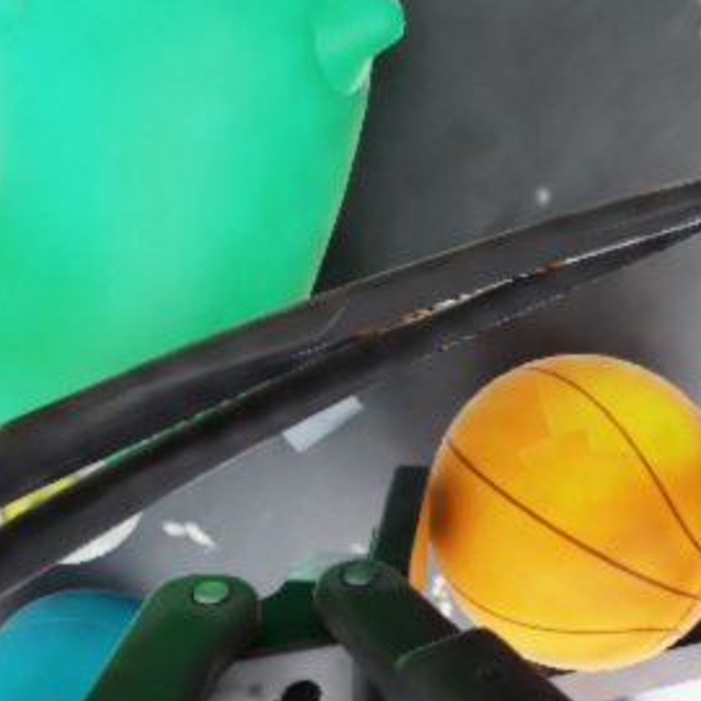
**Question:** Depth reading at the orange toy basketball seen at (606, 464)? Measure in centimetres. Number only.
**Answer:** 13.8

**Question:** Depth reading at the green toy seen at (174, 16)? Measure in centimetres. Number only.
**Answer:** 12.0

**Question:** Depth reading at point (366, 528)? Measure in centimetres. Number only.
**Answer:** 21.2

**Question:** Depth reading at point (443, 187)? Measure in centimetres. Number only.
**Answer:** 18.5

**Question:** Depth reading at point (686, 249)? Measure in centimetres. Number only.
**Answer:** 18.0

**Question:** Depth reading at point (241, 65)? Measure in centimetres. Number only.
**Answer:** 12.4

